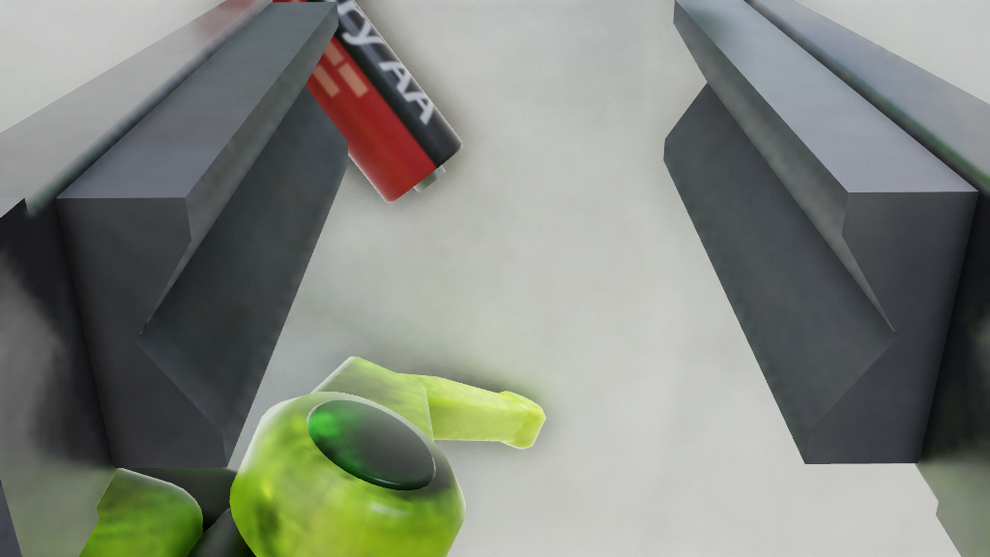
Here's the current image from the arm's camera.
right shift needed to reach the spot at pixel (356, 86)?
No
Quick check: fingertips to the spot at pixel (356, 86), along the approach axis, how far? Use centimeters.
1.6 centimeters
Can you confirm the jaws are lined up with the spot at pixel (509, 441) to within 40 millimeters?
No
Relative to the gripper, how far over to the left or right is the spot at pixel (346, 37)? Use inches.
Left by 0.8 inches
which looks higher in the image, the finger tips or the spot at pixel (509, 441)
The finger tips
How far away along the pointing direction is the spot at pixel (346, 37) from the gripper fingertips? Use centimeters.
1.8 centimeters
